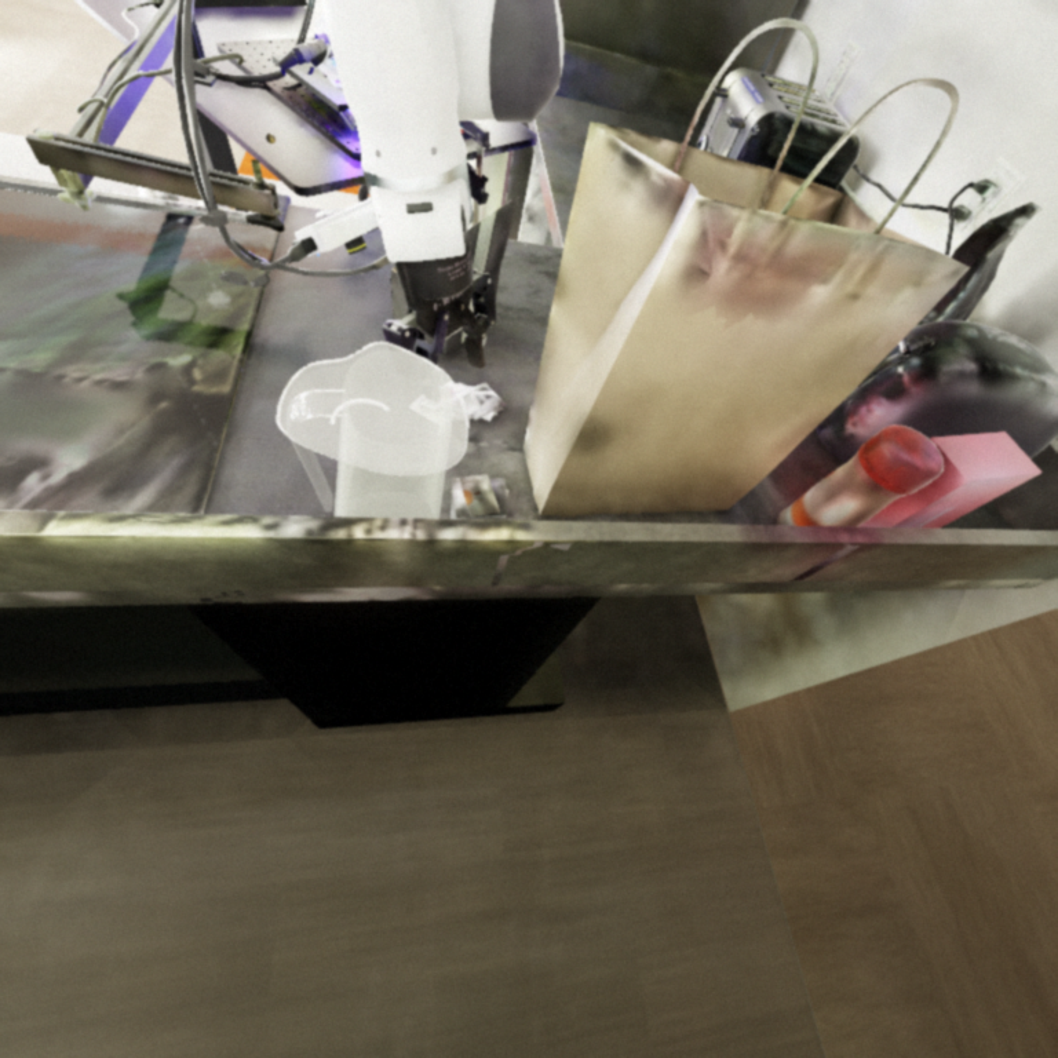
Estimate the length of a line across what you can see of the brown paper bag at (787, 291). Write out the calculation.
Physical size ≈ 30.3 cm
Edge pixels: (563, 245), (922, 319)
Size in pixels = √((922 - 563)² + (319 - 245)²) = 367 px
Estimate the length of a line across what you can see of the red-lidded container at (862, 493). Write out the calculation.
Physical size ≈ 6.4 cm
Edge pixels: (842, 465), (877, 513)
Size in pixels = √((877 - 842)² + (513 - 465)²) = 59 px
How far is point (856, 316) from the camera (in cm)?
37.9
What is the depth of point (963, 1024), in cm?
112.7
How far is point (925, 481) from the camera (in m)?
0.475
